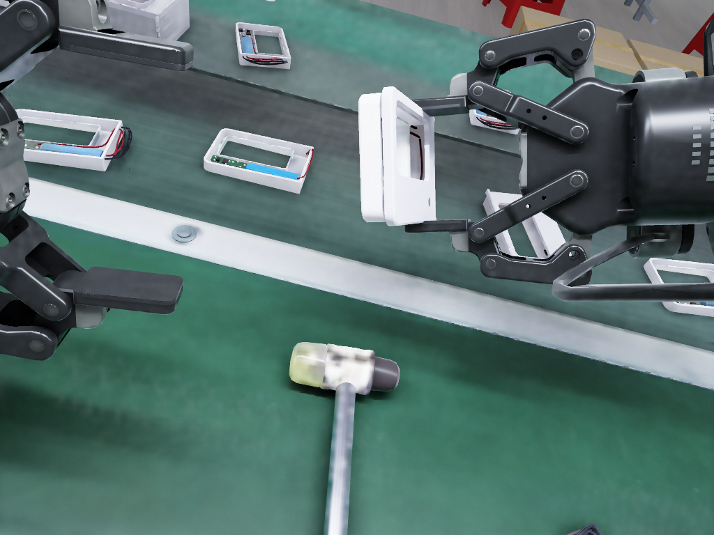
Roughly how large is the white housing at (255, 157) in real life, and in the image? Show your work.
Actual size ≈ 10.0 cm
Opposite edges: (210, 146), (308, 170)
Size in the image = √((308 − 210)² + (170 − 146)²) = 101 px
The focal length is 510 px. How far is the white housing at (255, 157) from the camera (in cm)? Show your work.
Distance from the camera = focal length × actual size / size in the image = 510 × 10.0 / 101 = 50.5 cm
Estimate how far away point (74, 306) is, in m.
0.203
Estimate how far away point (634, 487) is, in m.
0.353
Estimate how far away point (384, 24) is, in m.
0.810
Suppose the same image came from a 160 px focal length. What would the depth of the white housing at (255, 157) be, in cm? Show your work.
Distance from the camera = focal length × actual size / size in the image = 160 × 10.0 / 101 = 15.8 cm
